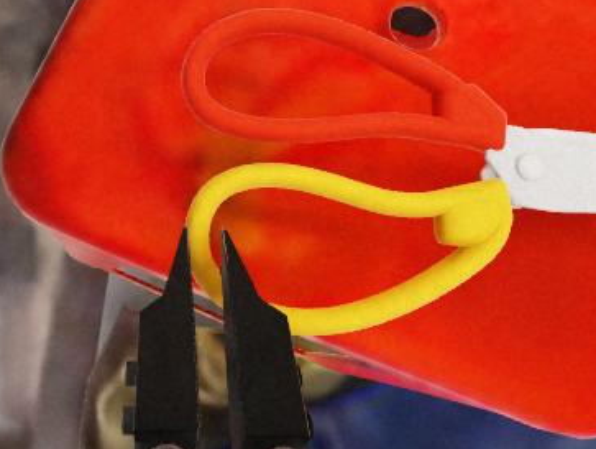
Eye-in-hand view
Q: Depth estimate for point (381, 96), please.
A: approximately 20.9 cm
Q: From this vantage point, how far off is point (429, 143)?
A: approximately 21.3 cm
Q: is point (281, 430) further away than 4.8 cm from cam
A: yes
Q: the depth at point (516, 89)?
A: approximately 22.3 cm
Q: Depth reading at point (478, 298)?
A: approximately 21.6 cm
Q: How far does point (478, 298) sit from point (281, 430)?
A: approximately 13.4 cm
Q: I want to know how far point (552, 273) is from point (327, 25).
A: approximately 13.3 cm
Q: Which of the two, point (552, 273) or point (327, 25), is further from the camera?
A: point (552, 273)
